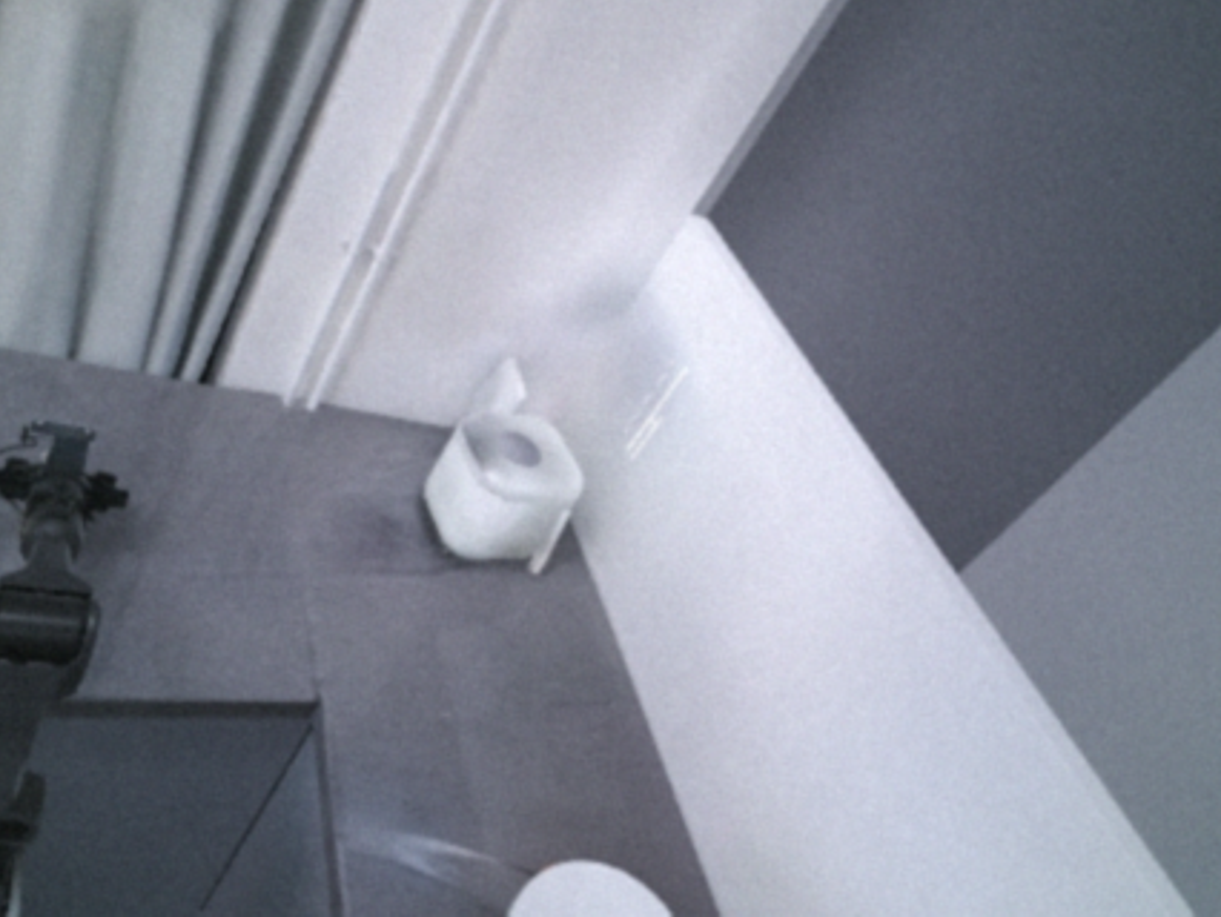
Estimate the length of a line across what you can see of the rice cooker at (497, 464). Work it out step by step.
Physical size ~ 23.2 cm
Opposite edges: (450, 440), (572, 502)
Size in the image = sqrt((572 - 450)**2 + (502 - 440)**2) = 137 px
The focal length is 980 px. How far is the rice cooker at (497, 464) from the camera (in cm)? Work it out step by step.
Distance from the camera = focal length * physical size / size in the image = 980 * 23.2 / 137 = 166.0 cm
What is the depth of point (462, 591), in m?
1.62
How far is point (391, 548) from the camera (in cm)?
161.6
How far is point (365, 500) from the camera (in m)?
1.67
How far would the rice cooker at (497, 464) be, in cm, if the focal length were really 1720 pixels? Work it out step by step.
Distance from the camera = focal length * physical size / size in the image = 1720 * 23.2 / 137 = 291.3 cm
